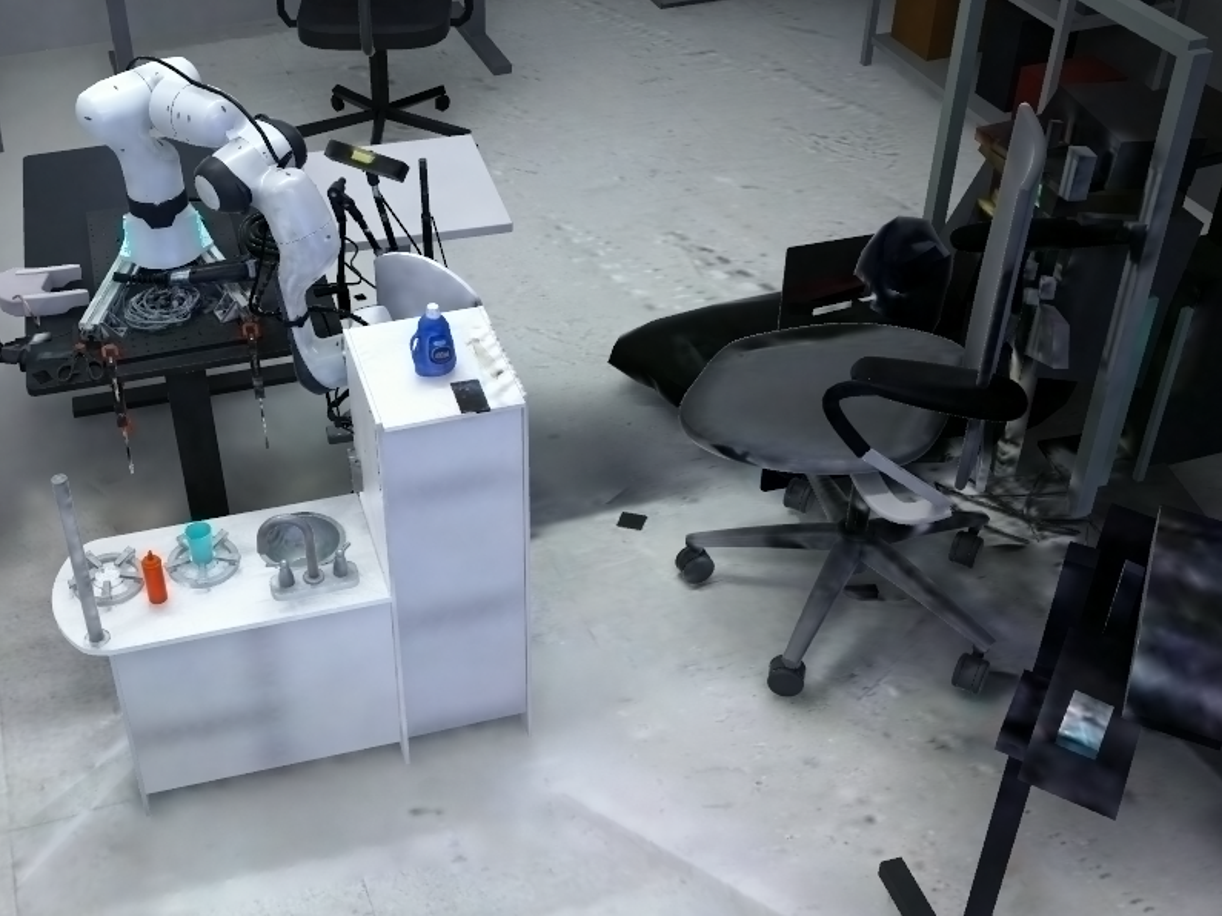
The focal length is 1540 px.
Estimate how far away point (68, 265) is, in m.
3.097
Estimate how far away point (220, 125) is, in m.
2.682
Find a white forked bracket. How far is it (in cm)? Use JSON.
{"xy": [54, 303], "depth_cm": 301.3}
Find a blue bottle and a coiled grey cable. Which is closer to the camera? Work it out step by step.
Blue bottle: pixel (426, 352), depth ≈ 255.4 cm
Coiled grey cable: pixel (179, 311), depth ≈ 295.6 cm
Compare the depths: 255.4 < 295.6
Closer to the camera: blue bottle
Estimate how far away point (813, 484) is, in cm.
343.5
